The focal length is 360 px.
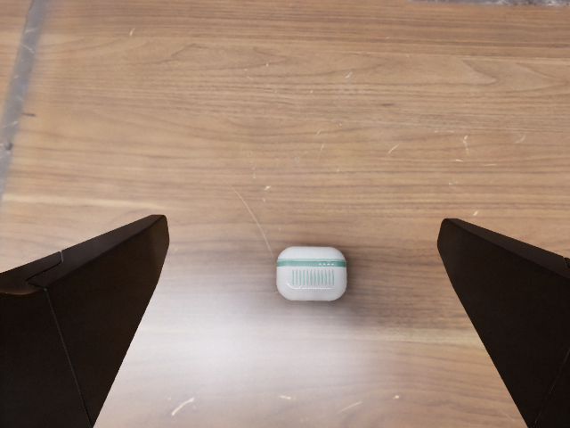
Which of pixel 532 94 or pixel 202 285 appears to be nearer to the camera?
pixel 202 285

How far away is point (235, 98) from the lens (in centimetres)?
35.2

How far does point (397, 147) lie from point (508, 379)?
0.942 feet

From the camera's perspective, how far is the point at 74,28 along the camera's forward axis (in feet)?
1.191

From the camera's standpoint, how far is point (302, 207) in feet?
1.080

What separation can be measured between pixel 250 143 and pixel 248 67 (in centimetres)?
8.2

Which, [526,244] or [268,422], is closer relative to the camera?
[526,244]

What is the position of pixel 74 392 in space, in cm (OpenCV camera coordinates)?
(-4.2, 3.5, 7.1)

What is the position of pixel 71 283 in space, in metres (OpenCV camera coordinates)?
(-0.040, 0.013, 0.068)

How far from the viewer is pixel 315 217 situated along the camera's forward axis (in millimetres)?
328

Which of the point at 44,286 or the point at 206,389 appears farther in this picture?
the point at 206,389

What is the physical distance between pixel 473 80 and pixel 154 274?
1.256 feet

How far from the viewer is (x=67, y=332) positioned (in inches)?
2.65

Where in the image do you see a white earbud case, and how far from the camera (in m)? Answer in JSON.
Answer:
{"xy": [321, 282], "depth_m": 0.293}

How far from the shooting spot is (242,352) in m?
0.299

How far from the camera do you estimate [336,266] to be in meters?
0.297

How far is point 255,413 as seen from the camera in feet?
0.949

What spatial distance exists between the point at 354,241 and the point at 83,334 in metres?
0.273
